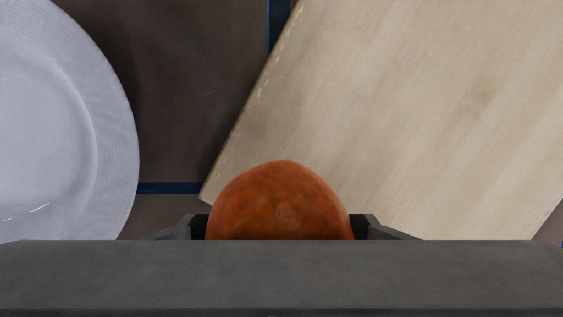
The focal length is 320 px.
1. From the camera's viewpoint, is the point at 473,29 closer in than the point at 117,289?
no
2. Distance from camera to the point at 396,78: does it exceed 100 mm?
yes
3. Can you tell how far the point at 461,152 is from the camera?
233 mm, roughly.
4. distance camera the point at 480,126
I'd estimate 229 mm.
